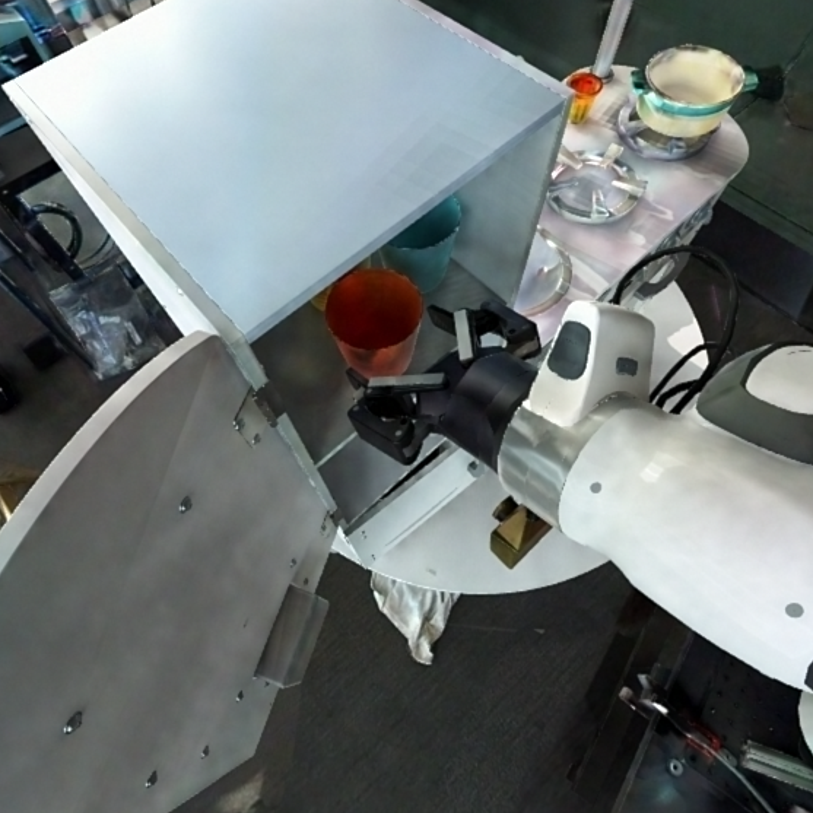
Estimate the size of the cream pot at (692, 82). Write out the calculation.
True size ≈ 13.3 cm
Edges: (665, 49), (718, 123)
Size in pixels = √((718 − 665)² + (123 − 49)²) = 91 px
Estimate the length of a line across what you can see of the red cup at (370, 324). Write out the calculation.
True size ≈ 7.8 cm
Edges: (327, 324), (420, 324)
Size in pixels = 420 − 327 = 93 px
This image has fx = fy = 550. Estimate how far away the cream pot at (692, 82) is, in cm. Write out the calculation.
Distance from the camera = focal length × true size / size in pixels = 550 × 13.3 / 91 = 80.4 cm
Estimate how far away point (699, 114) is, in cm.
73.8
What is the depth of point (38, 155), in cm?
160.4
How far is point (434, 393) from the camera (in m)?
0.39
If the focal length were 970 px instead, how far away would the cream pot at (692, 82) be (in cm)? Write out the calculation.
Distance from the camera = focal length × true size / size in pixels = 970 × 13.3 / 91 = 141.8 cm
